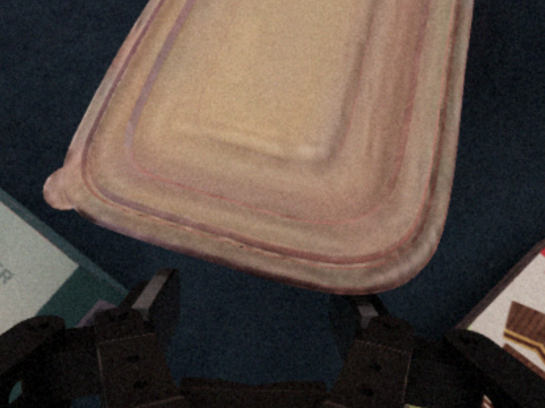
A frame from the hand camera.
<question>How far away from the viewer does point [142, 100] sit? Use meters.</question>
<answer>That's 0.149 m.</answer>
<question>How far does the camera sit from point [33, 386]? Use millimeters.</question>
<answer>About 97 mm from the camera.</answer>
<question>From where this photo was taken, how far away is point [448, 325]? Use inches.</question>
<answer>Depth: 10.3 in.</answer>
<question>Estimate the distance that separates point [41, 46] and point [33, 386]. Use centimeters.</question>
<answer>~34.5 cm</answer>
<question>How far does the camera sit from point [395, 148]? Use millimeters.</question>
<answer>About 142 mm.</answer>
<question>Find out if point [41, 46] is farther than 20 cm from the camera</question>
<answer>Yes</answer>
